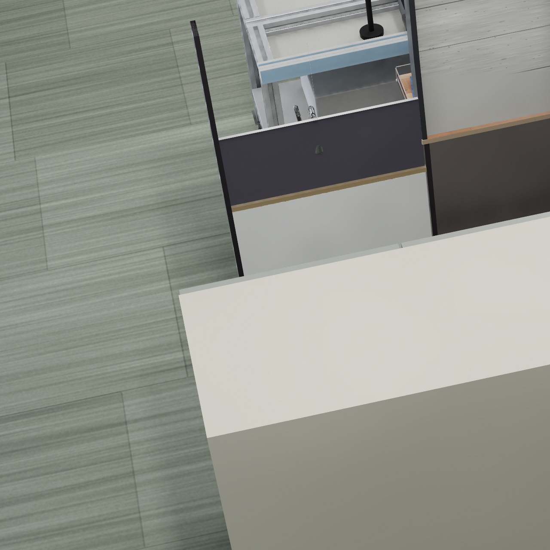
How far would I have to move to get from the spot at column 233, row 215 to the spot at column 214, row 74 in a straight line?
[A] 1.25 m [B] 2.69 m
[A]
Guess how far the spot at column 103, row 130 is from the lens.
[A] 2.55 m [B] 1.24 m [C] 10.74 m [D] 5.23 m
[D]
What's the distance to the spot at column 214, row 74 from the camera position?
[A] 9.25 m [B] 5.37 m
[B]
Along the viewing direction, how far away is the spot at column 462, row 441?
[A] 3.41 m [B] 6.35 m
[A]
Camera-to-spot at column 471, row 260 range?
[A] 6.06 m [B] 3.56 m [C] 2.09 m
[B]
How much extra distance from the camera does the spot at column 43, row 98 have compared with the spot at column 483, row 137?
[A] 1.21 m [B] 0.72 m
[A]
